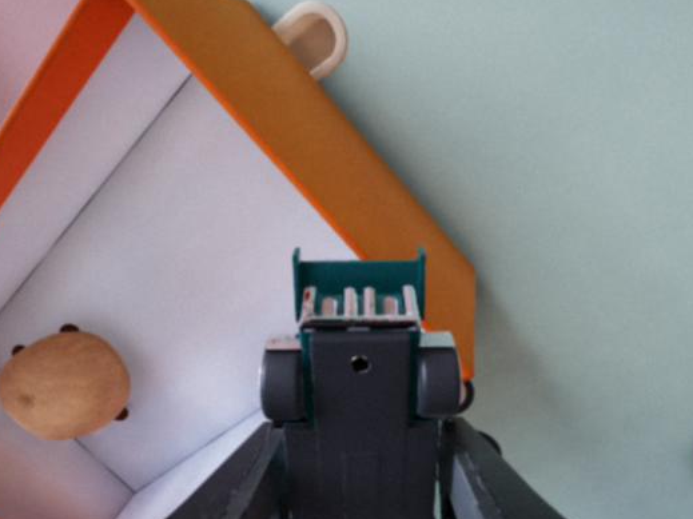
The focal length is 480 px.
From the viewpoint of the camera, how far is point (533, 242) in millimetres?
172

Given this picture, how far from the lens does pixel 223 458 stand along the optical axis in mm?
214

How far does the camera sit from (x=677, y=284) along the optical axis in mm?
164

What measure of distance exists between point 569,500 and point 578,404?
5.4cm

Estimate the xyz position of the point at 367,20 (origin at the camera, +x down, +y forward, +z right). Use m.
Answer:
(-0.080, 0.158, 0.007)

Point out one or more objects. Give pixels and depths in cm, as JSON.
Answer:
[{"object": "brown plush toy", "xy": [38, 388], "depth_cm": 21.8}]

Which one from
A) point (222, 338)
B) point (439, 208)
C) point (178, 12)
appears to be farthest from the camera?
point (222, 338)

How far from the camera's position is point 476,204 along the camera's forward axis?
0.172m

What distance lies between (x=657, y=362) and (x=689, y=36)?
114 millimetres

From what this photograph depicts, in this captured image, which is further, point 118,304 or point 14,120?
point 118,304

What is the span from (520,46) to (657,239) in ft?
0.267

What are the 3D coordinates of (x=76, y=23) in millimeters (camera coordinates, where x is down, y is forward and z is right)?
(-53, 110, -61)

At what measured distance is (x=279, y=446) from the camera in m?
0.084

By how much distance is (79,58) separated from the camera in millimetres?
122

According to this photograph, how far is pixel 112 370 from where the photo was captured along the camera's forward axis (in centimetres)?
22.9

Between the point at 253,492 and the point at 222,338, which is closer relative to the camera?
the point at 253,492

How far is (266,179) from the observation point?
187 millimetres

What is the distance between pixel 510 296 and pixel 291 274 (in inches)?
3.51
